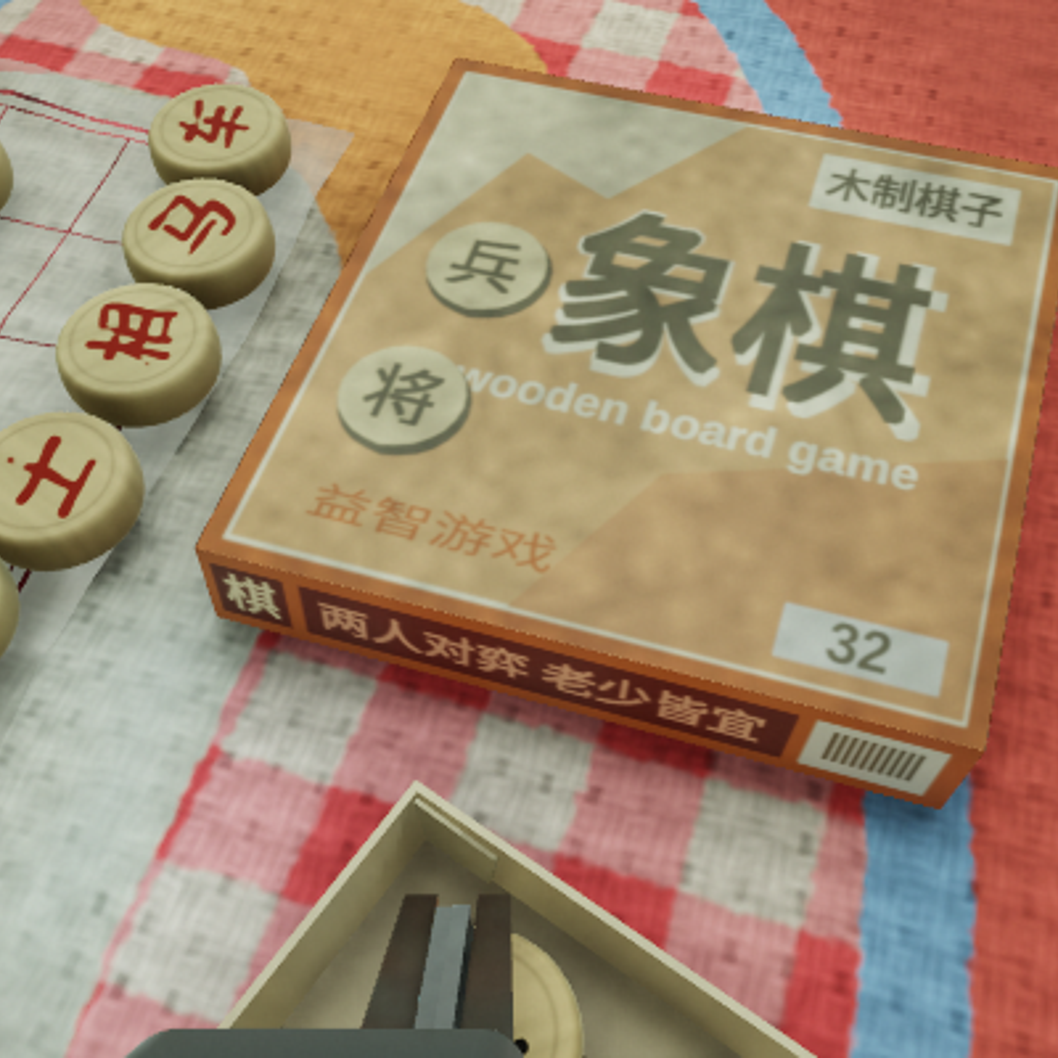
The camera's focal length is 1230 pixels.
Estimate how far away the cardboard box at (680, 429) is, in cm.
20.4
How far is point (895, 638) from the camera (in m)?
0.182
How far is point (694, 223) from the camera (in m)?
0.228
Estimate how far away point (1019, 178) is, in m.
0.235
